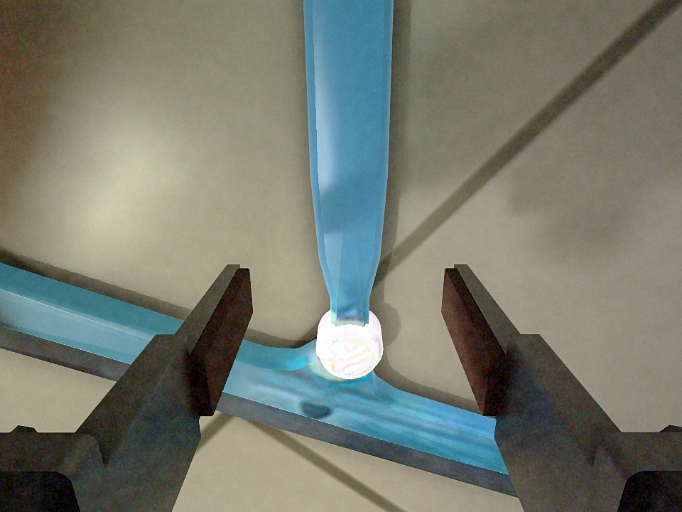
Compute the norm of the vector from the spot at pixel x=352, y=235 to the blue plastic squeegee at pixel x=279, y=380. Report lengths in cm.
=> about 7.5 cm
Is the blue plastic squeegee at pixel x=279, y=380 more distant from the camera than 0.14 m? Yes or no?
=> yes
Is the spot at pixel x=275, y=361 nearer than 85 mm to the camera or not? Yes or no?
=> no
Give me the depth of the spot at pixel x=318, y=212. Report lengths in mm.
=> about 170 mm
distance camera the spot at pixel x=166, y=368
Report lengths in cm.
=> about 8.1 cm
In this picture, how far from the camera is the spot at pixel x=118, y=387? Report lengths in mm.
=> about 75 mm
